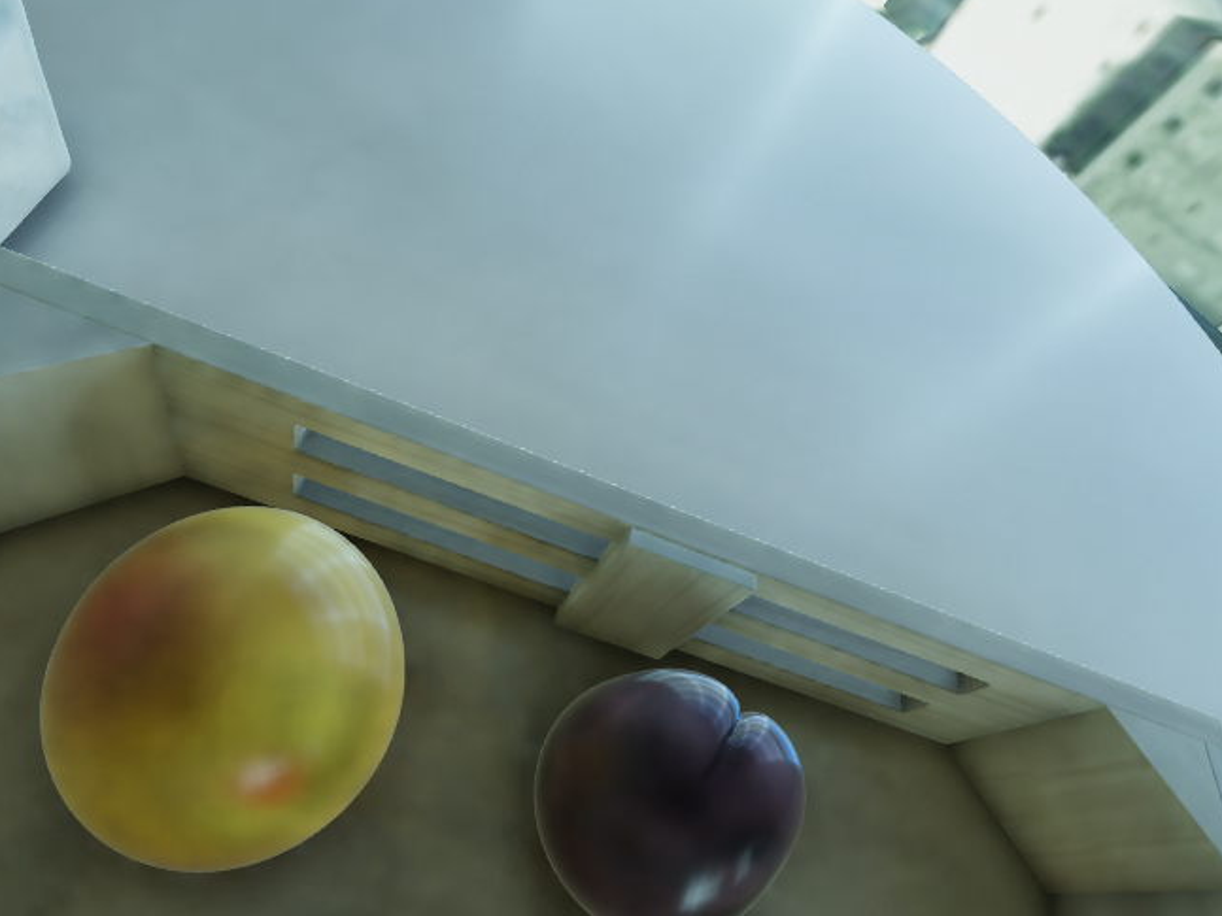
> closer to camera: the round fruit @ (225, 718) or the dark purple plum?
the round fruit
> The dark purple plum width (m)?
around 0.049 metres
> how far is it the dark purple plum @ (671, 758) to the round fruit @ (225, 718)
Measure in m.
around 0.072 metres
